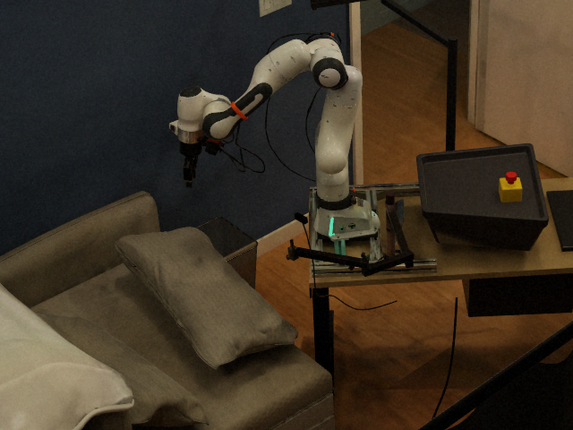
<question>How far from the camera would you say the spot at (x=370, y=225) is?</question>
<answer>4.83m.</answer>
<question>More than 2.3m between the camera and the grey pillow at (x=166, y=262)? True or false?</question>
<answer>True.</answer>
<question>The spot at (x=258, y=151) or the spot at (x=312, y=380), farther from camera?</question>
<answer>The spot at (x=258, y=151).</answer>
<question>distance from the grey pillow at (x=166, y=262) to the spot at (x=312, y=380)?</question>
<answer>0.66m.</answer>
